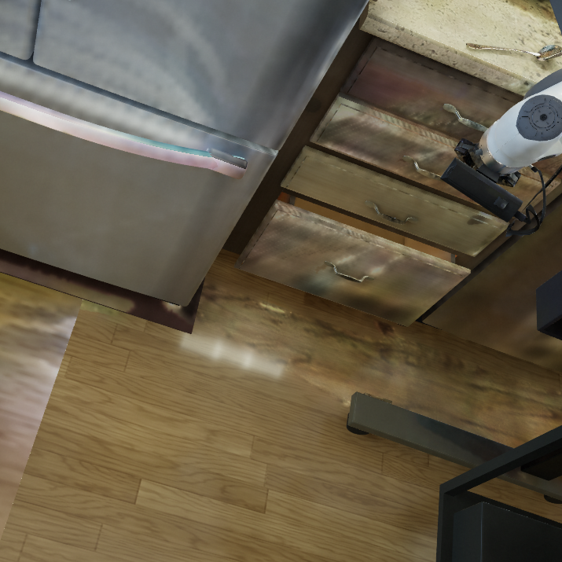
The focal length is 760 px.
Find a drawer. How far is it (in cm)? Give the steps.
Position in the image: (389, 200)
Opposite edges: (291, 165), (492, 240)
Apparent size = √((492 − 291)² + (240 − 165)²) = 215 px
Physical size ≈ 48.1 cm
Depth = focal length × physical size / apparent size = 760 × 48.1 / 215 = 170.0 cm
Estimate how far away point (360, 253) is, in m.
1.733
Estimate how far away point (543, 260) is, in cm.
168.6
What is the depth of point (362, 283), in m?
1.827
